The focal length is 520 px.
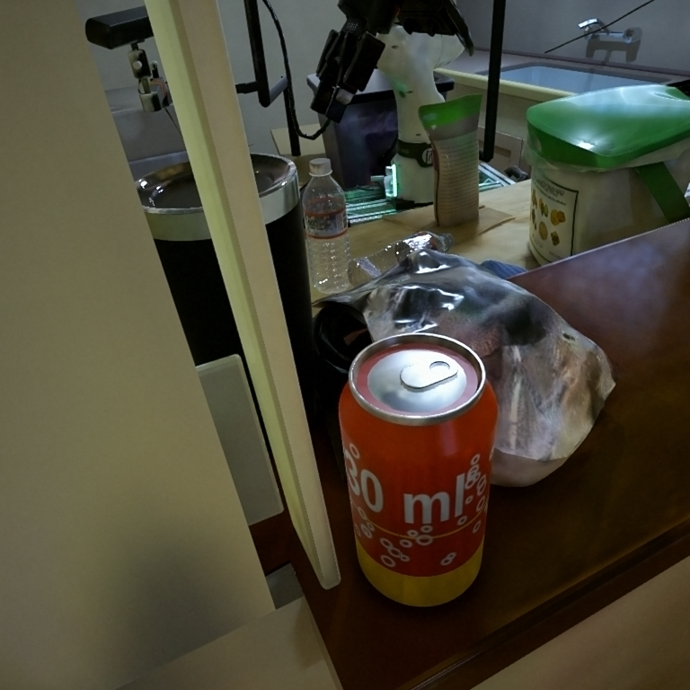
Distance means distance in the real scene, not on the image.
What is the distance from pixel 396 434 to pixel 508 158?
232.2cm

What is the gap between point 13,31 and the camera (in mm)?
109

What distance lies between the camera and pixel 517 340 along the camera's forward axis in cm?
30.6

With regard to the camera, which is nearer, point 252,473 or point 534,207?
point 252,473

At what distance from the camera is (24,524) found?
0.563 feet

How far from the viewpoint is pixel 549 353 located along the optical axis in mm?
306

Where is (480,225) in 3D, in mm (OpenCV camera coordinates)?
(251, -221, 959)

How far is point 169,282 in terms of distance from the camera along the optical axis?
0.857 feet

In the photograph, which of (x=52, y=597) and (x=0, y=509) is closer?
(x=0, y=509)

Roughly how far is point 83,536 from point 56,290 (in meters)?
0.10

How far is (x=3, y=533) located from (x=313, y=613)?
0.15 metres

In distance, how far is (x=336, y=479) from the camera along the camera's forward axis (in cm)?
32.0

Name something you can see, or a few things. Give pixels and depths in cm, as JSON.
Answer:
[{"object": "flat brown sheet", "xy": [419, 220], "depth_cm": 100.7}, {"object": "red soda can", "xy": [395, 447], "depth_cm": 18.6}, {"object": "green white bag", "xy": [453, 171], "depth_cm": 90.9}, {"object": "clear water bottle", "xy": [325, 234], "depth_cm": 74.5}]

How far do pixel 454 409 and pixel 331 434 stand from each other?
16.9 cm

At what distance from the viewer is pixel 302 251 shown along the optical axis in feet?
0.92

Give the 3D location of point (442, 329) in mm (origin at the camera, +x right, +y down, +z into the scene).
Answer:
(58, -9, 305)

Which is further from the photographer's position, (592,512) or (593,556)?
(592,512)

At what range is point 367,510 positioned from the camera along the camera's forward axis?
21.8cm
